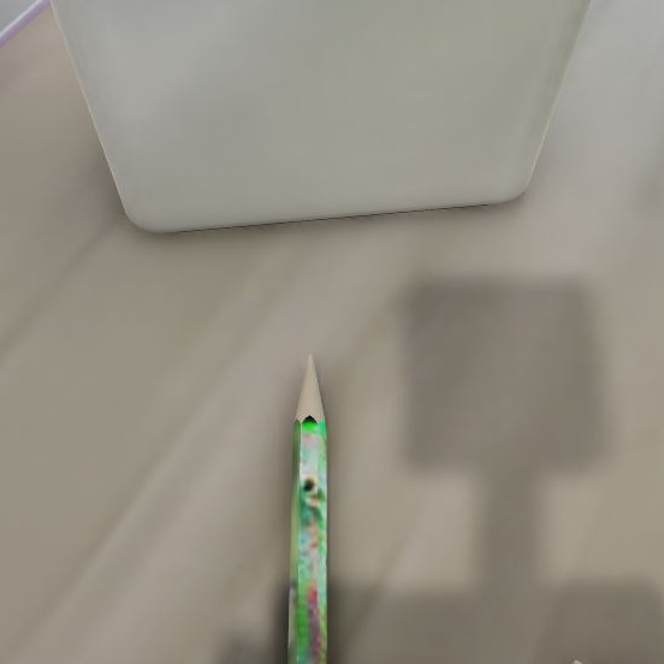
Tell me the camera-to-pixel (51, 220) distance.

approx. 208 mm

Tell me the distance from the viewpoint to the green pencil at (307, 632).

approx. 140 mm

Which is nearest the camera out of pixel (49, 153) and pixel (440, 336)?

pixel (440, 336)

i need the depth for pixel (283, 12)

approx. 157 mm

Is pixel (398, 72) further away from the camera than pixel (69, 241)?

no

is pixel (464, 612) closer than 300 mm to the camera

yes

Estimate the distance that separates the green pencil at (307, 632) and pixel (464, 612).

approx. 33 mm

